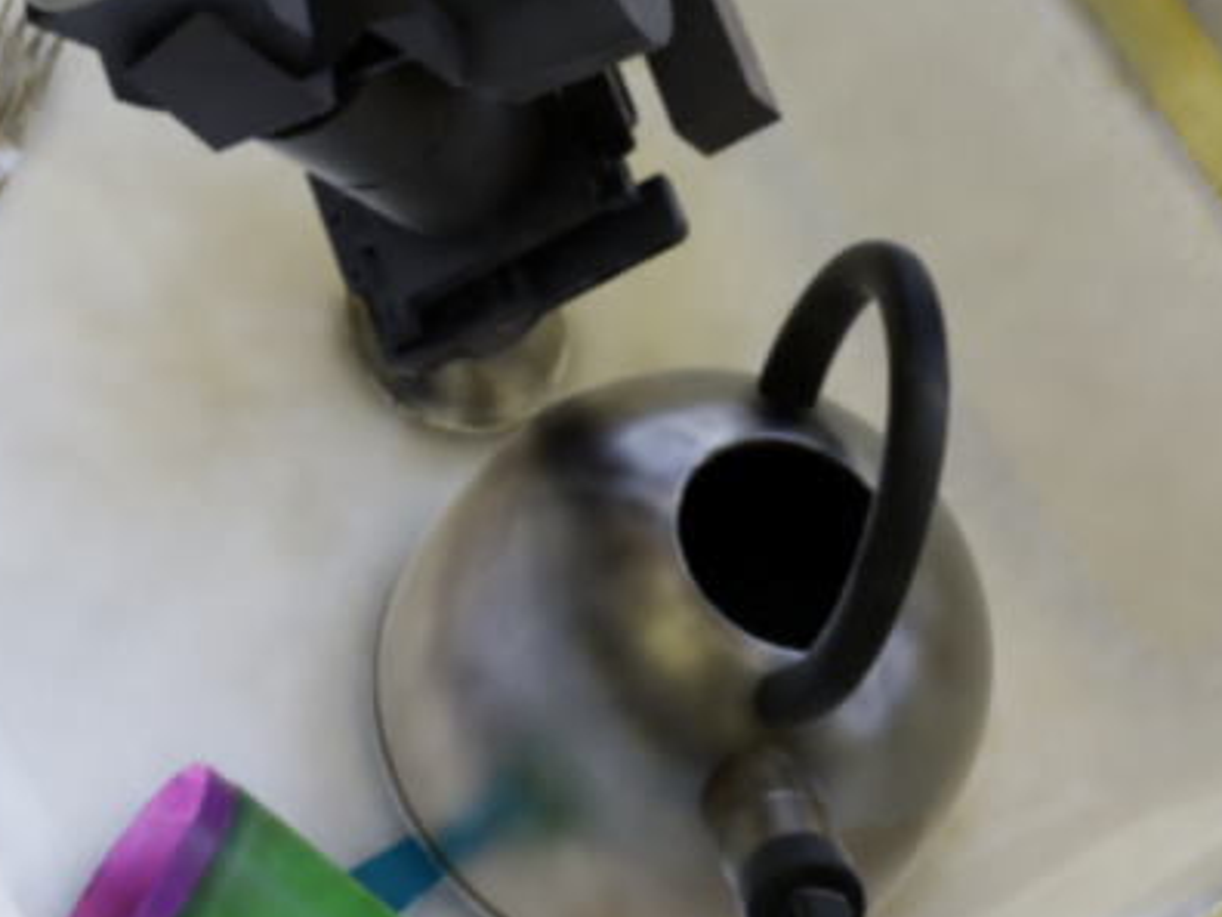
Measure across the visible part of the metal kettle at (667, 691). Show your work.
Real span ≈ 19.5 cm
Opposite edges: (410, 829), (963, 534)
Apparent span = √((963 - 410)² + (829 - 534)²) = 627 px
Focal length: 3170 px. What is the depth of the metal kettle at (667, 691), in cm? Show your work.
Depth = focal length · real span / apparent span = 3170 · 19.5 / 627 = 98.6 cm
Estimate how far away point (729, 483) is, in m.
1.095
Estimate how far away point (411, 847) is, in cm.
99.8
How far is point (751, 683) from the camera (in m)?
0.926
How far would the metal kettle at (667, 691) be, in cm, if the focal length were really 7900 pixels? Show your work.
Depth = focal length · real span / apparent span = 7900 · 19.5 / 627 = 245.7 cm
